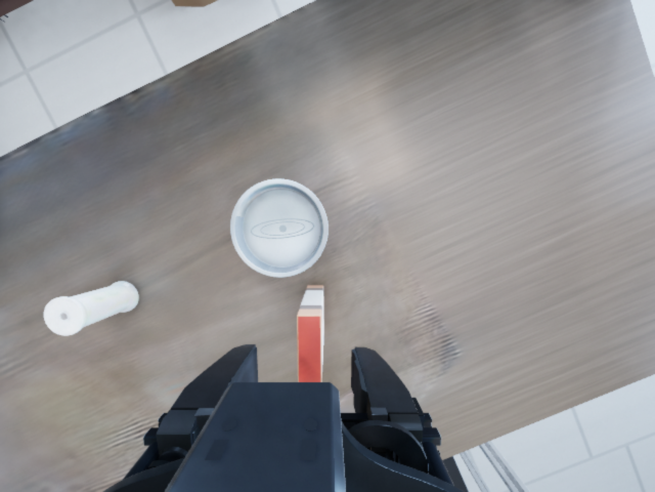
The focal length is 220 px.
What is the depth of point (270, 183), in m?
0.140
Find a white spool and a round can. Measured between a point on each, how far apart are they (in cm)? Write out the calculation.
White spool: at (126, 297), depth ≈ 19.9 cm
Round can: at (295, 221), depth ≈ 14.9 cm
Gap across the image ≈ 17.1 cm
Depth gap = 19.9 - 14.9 = 5.0 cm
Total distance = √(gap across the image² + depth gap²) = √(17.1² + 5.0²) = 17.8 cm
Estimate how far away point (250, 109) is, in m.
0.196
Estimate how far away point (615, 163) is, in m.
0.199
